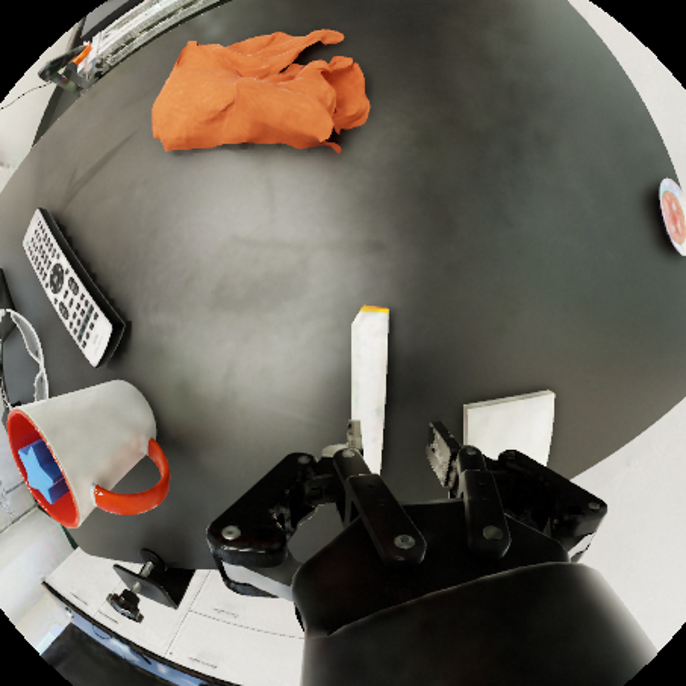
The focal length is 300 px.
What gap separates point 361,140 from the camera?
0.18m

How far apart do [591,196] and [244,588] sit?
1.097 feet

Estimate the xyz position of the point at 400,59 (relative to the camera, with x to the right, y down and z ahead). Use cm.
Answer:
(4.5, -23.5, 16.2)

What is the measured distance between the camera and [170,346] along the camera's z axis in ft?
0.67

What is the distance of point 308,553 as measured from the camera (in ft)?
0.74

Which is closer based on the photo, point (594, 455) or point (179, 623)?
point (594, 455)

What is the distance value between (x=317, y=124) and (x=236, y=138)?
2.36 inches

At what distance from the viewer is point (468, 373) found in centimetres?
19.6

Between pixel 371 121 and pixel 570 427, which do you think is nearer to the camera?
pixel 371 121

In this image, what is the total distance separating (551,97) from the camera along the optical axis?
0.512ft

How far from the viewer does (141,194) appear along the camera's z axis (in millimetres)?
188

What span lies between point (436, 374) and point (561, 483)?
0.12 m

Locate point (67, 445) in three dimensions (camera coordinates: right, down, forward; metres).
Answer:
(-0.165, 0.058, 0.114)

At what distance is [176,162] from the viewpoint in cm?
18.3

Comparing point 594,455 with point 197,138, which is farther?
point 594,455

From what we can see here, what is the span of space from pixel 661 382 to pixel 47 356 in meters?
0.68

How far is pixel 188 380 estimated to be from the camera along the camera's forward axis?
20.7cm

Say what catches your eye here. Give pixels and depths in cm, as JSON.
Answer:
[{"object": "orange cloth", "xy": [232, 91], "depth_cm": 13.6}, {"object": "black table clamp", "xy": [174, 589], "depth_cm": 24.2}, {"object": "white remote control", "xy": [79, 299], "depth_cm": 18.1}, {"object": "clear safety glasses", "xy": [26, 330], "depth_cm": 20.4}]
